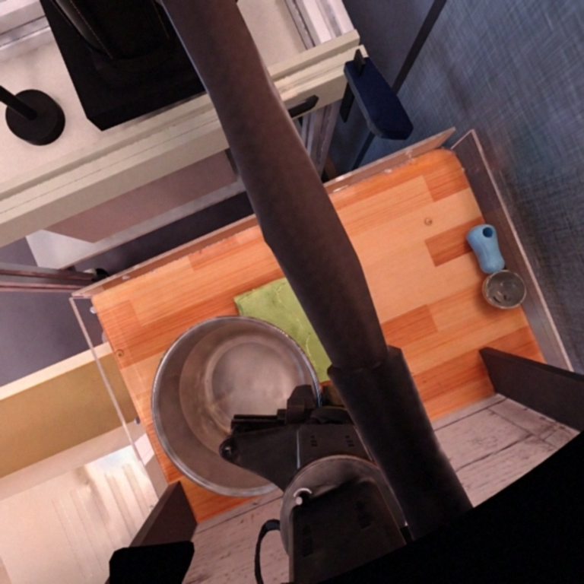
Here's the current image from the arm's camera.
Q: What's the range from the camera to the kitchen furniture at pixel column 23, row 382 (centimeters)?
A: 35.0 centimetres
Q: Please report the distance between the lens and point column 321, row 377. (in centimeters)
A: 26.6 centimetres
Q: Tell me the distance from the viewpoint to point column 95, row 42. (in centimeters)
A: 22.4 centimetres
Q: Q: distance between the kitchen furniture at pixel column 23, row 382 and point column 52, row 268 (centimeters)?
A: 33.6 centimetres
Q: Please report the distance between the lens and point column 153, row 18. (in centimeters)
A: 21.3 centimetres
Q: Give me the direct distance from point column 377, row 577 to point column 112, row 75. (in centimeters)
A: 35.5 centimetres
Q: Camera-to-point column 377, row 577 range (centimeters)?
A: 1.4 centimetres
